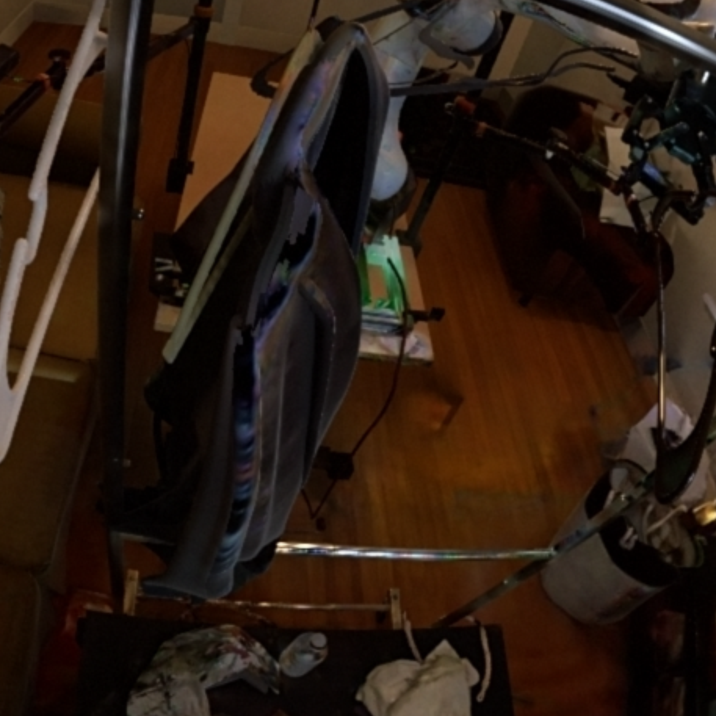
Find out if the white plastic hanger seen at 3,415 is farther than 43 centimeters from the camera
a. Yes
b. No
b
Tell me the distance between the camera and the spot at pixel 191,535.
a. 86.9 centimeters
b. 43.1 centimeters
b
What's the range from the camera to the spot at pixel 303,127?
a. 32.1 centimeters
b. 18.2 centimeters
a
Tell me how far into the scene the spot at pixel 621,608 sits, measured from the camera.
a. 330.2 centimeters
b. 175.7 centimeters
b
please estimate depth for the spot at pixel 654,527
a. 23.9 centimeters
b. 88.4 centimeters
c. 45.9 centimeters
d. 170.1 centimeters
d
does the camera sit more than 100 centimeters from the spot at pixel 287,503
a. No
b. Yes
a
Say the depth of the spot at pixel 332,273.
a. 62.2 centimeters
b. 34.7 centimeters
b
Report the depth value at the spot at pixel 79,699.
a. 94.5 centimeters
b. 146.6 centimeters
a
